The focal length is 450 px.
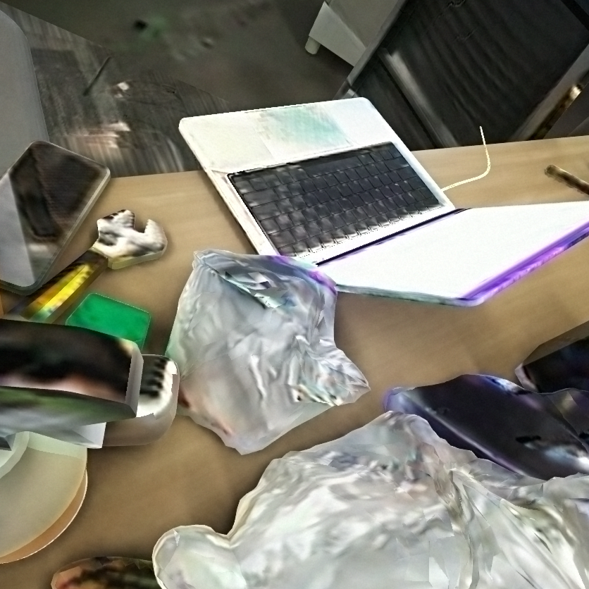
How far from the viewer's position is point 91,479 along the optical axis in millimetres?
317

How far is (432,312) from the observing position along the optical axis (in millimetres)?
516

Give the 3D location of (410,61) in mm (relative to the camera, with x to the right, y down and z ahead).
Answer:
(288, -577, 1112)

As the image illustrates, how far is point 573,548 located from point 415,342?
0.24m

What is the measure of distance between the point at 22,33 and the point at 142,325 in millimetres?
657

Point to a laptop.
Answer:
[359, 206]

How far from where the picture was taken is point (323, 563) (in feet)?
0.75

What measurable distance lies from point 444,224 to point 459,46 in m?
0.70

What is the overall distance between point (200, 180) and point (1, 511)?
0.37 m

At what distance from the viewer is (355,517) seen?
264 mm

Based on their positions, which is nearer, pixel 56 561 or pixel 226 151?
pixel 56 561

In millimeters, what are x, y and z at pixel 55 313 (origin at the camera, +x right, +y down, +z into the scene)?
(-184, 14, 350)

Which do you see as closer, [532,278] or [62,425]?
[62,425]

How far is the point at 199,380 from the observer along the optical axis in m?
0.34

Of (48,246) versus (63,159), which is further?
(63,159)

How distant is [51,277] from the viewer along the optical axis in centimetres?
37.5

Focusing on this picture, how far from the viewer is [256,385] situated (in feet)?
1.12

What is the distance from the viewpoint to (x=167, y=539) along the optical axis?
0.25 meters
